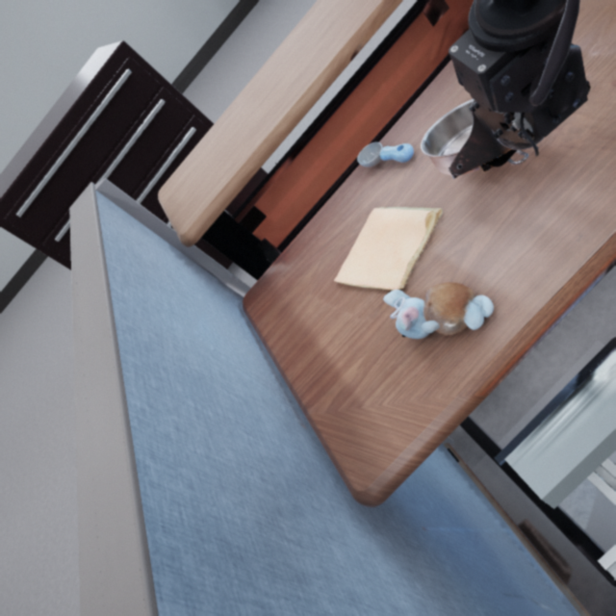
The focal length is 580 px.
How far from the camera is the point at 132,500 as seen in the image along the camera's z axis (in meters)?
0.300

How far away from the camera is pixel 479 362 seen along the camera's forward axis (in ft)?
1.583

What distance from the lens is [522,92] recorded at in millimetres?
308

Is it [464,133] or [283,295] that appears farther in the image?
[283,295]

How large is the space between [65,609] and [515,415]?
5.070 ft

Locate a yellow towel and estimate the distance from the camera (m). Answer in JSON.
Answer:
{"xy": [385, 255], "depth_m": 0.631}

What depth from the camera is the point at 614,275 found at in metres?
1.156

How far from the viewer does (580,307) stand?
1.170 m

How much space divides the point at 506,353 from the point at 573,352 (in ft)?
2.452

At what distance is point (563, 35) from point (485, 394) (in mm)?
298

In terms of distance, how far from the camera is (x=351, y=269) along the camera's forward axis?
65.9 cm

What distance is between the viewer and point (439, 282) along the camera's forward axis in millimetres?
563

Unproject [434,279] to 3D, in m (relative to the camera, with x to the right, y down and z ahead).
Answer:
(0.124, -0.028, 0.569)

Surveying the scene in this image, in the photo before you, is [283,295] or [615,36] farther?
[283,295]

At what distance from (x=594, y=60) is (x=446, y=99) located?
0.599 ft

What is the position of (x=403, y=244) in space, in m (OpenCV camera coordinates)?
(0.102, -0.067, 0.620)

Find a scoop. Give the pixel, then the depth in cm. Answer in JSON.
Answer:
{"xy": [403, 150], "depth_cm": 69.4}

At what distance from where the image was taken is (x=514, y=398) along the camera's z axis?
1163 millimetres

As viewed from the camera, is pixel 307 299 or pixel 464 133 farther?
pixel 307 299
